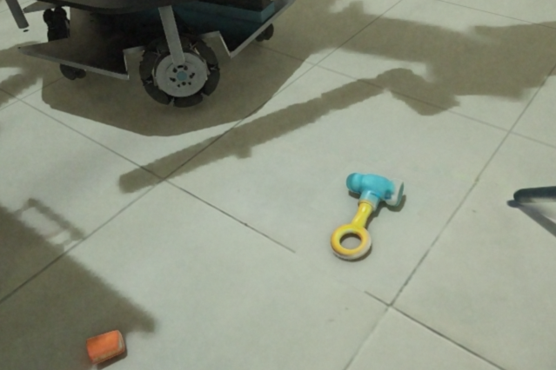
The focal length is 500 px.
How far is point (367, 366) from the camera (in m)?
0.618
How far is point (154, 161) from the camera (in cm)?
91.0
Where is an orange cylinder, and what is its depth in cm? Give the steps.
Location: (110, 342)
Edges: (101, 334), (109, 358)
Size in pixels = sqrt((109 - 101)^2 + (358 - 334)^2) = 25 px
True size: about 3.1 cm
Distance = focal length * true size / size in pixels = 500 * 3.1 / 25 = 62.0 cm
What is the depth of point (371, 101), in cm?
102.9
